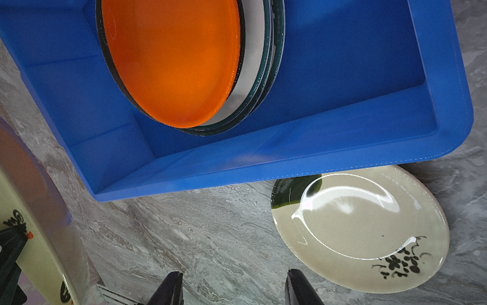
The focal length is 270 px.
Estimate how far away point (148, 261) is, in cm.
54.9
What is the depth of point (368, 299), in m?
0.290
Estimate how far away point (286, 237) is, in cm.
29.2
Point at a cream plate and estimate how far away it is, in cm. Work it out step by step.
Pixel: (340, 229)
Opposite edges: (284, 242), (447, 222)
Size in the image = sqrt((447 - 284)**2 + (242 - 222)**2) = 164 px
Physical size ~ 14.9 cm
Distance = focal length * physical size / size in the image = 270 * 14.9 / 164 = 24.5 cm
